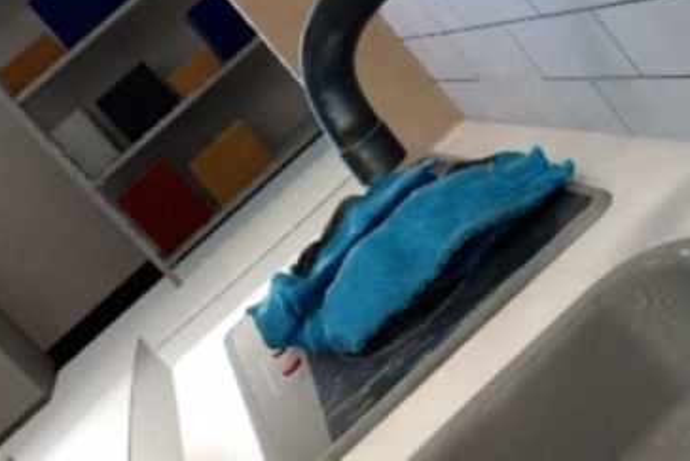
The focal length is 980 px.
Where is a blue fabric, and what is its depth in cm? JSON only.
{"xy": [440, 221], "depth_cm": 46.8}
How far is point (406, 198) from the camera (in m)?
0.52
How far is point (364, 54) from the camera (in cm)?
68.7
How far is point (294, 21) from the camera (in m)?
0.68
